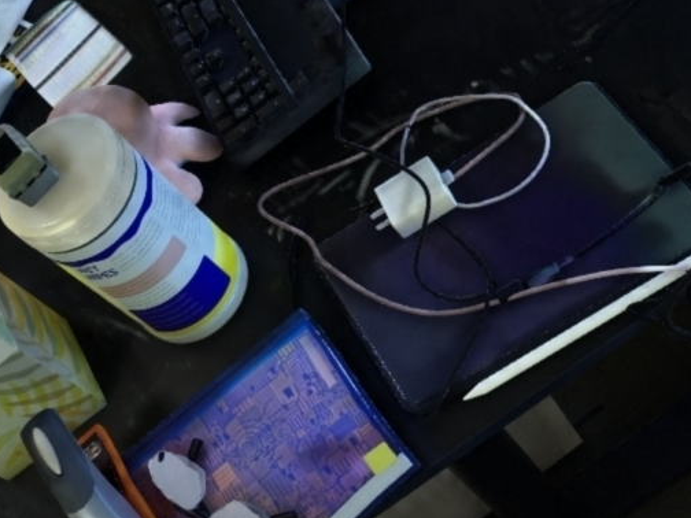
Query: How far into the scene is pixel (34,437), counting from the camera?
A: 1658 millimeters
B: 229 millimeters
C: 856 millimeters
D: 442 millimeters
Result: C
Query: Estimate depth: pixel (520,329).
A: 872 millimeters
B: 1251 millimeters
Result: A
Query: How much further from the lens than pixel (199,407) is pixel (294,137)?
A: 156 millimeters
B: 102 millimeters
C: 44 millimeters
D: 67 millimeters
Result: A
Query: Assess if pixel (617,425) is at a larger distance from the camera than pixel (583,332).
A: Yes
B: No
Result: A
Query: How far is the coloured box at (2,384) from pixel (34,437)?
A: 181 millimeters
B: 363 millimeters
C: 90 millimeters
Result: C
